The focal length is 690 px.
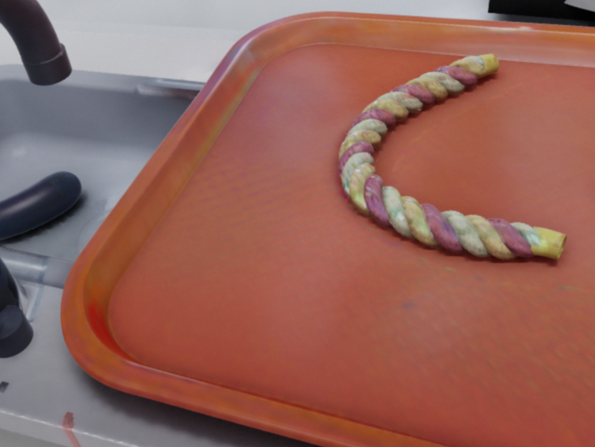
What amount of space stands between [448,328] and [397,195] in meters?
0.069

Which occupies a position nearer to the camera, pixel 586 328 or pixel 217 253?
pixel 586 328

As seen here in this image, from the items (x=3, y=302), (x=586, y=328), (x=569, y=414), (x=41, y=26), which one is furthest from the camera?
(x=41, y=26)

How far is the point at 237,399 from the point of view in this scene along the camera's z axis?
0.811 ft

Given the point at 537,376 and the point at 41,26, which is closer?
the point at 537,376

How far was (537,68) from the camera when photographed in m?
0.414

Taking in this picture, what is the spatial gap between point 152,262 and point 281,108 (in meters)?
0.135

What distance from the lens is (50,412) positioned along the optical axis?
10.77 inches

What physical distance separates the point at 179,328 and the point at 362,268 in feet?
0.280

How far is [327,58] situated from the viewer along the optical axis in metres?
0.443

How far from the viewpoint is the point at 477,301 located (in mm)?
291

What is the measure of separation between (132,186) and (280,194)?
0.075m

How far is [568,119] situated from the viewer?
1.232 ft

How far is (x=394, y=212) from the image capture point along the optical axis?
314 millimetres

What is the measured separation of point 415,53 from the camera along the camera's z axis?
438mm

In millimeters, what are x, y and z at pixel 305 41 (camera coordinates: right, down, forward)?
(5, -121, 457)

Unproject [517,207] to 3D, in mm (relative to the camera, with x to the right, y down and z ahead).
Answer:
(104, -8, 330)
